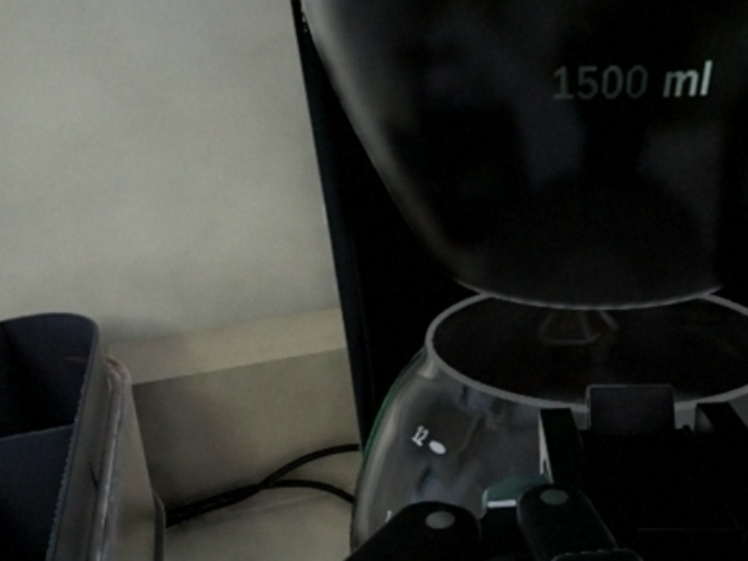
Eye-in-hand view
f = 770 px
the black coffee maker near 694,71 side relative to gripper (left/right) ... Right
the black power cord relative offset (hand frame) ... Left: 0.217 meters, then down: 0.171 meters, then forward: 0.249 meters
fingers to the black coffee maker near 694,71 forward along the gripper's axis ... 0.034 meters
